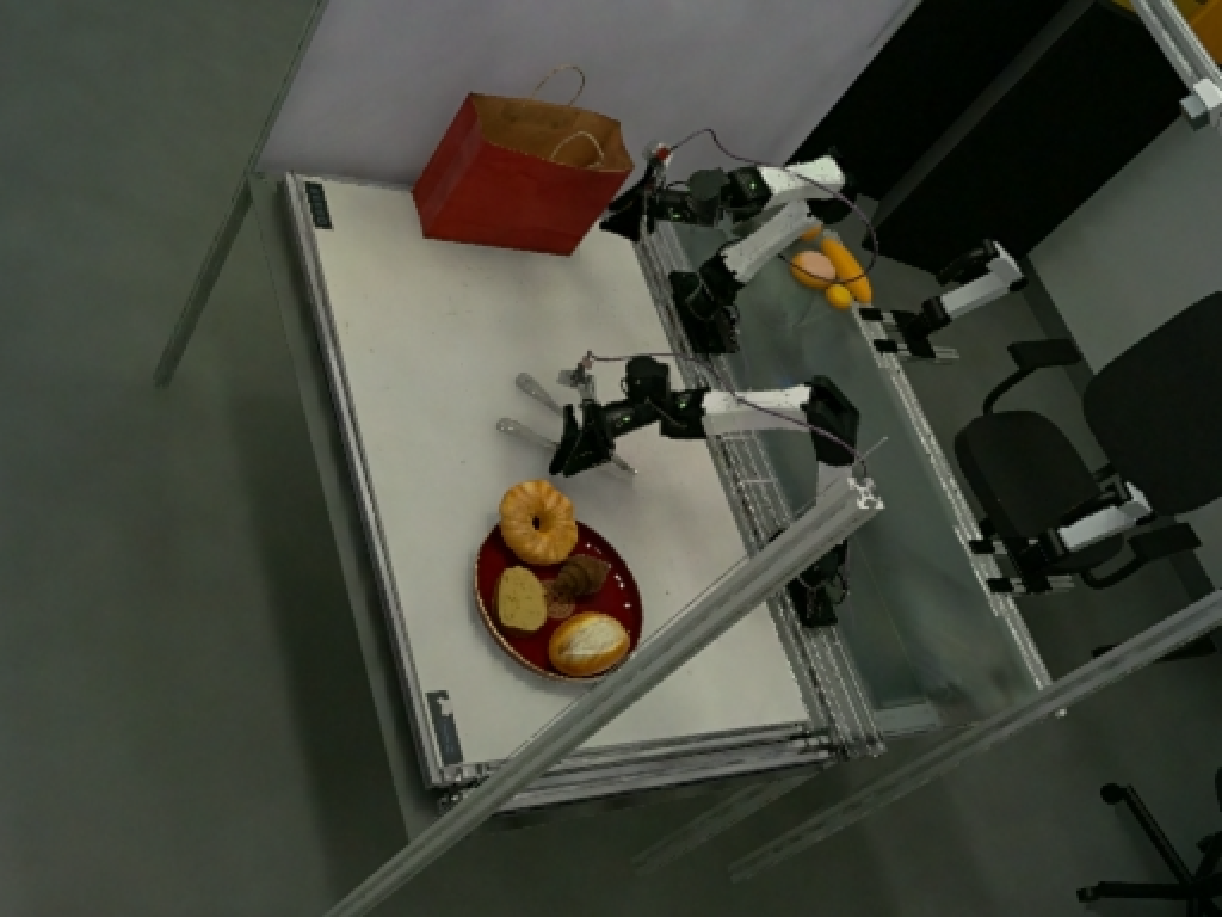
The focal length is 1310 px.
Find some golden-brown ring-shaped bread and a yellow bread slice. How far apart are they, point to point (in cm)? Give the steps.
Golden-brown ring-shaped bread: pixel (562, 536), depth: about 212.0 cm
Yellow bread slice: pixel (511, 593), depth: about 203.4 cm
Difference in the image plane: about 11.2 cm
Depth difference = 212.0 - 203.4 = 8.6 cm
Straight-line distance = sqrt(difference in the image plane^2 + depth difference^2) = sqrt(11.2^2 + 8.6^2) = 14.1 cm
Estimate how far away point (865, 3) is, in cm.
249.0
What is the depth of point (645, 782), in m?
2.048
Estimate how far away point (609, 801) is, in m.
2.048
